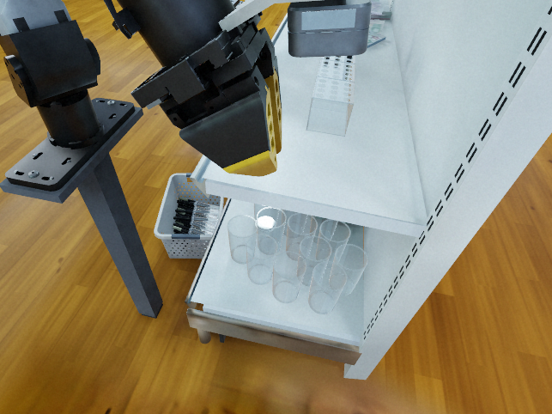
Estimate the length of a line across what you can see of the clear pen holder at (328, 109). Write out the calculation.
True size ≈ 6.1 cm
Edge pixels: (313, 90), (353, 97)
Apparent size = √((353 − 313)² + (97 − 90)²) = 41 px
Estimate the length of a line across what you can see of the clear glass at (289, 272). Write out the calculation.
True size ≈ 10.8 cm
Edge pixels: (288, 303), (290, 250)
Apparent size = √((290 − 288)² + (303 − 250)²) = 53 px
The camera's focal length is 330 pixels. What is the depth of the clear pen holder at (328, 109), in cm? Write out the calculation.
Distance = focal length × true size ÷ apparent size = 330 × 6.1 ÷ 41 = 49.1 cm
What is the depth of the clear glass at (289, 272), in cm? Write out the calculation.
Distance = focal length × true size ÷ apparent size = 330 × 10.8 ÷ 53 = 67.2 cm
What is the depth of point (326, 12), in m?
0.164
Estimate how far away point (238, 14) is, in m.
0.173
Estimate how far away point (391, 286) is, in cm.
50.3
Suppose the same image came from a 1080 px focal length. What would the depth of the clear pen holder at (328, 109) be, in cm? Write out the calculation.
Distance = focal length × true size ÷ apparent size = 1080 × 6.1 ÷ 41 = 160.7 cm
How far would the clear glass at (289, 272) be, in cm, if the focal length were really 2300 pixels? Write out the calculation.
Distance = focal length × true size ÷ apparent size = 2300 × 10.8 ÷ 53 = 468.7 cm
